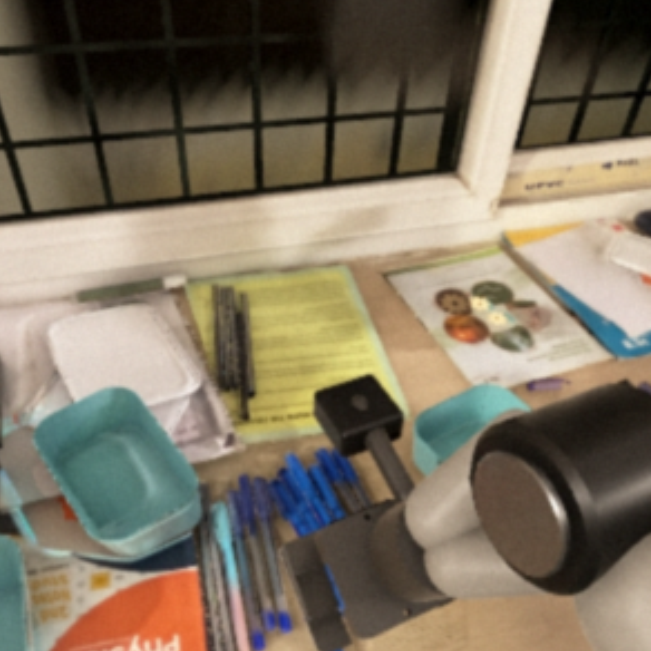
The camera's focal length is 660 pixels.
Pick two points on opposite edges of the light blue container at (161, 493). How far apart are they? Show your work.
True size ≈ 9.4 cm
Edges: (69, 502), (171, 440)
Size in pixels = √((171 - 69)² + (502 - 440)²) = 119 px
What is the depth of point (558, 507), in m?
0.21
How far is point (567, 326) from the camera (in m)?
0.80
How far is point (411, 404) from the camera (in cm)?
70.2
